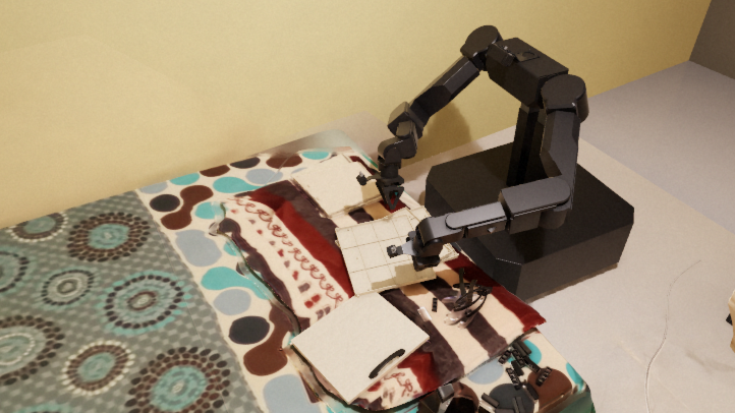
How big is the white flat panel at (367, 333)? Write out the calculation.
True size ≈ 27.9 cm
Endpoints: (319, 373), (397, 309)
Apparent size = sqrt((397 - 319)^2 + (373 - 309)^2) = 101 px
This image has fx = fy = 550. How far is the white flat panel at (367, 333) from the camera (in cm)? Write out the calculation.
Depth = focal length * true size / apparent size = 550 * 27.9 / 101 = 151.9 cm
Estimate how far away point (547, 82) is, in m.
1.600
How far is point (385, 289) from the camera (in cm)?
157.7
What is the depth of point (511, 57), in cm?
162.6
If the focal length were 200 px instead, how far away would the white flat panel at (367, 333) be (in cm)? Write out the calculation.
Depth = focal length * true size / apparent size = 200 * 27.9 / 101 = 55.2 cm
